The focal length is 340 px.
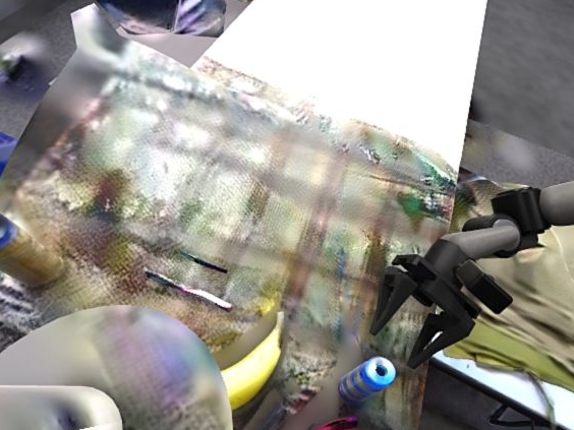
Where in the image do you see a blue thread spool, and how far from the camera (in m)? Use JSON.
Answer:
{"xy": [368, 374], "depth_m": 0.336}

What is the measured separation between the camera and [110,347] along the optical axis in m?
0.186

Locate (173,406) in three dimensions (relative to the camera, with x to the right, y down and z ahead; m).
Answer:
(-0.052, 0.090, 0.176)

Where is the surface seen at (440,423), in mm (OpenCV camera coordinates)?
(428, 572, 953)

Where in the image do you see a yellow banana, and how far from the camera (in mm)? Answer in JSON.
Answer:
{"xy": [257, 365], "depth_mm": 415}

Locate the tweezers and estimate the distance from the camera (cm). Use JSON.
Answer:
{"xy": [167, 281], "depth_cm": 48.5}

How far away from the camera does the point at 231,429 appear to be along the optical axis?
17.3cm

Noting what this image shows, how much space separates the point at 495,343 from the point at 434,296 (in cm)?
46.7

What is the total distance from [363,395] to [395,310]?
9.7 centimetres

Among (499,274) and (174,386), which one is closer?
(174,386)

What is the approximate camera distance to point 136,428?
17.2 cm

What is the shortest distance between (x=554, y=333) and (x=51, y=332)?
34.97 inches

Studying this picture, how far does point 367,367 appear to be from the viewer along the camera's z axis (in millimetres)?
339

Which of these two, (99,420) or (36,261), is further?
(36,261)

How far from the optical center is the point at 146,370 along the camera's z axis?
0.182 m

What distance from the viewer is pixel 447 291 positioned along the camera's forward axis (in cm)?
38.7

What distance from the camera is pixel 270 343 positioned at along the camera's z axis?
1.431ft

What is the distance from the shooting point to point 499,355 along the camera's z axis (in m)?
0.707

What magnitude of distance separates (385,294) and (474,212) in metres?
0.470

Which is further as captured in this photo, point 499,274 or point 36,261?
point 499,274
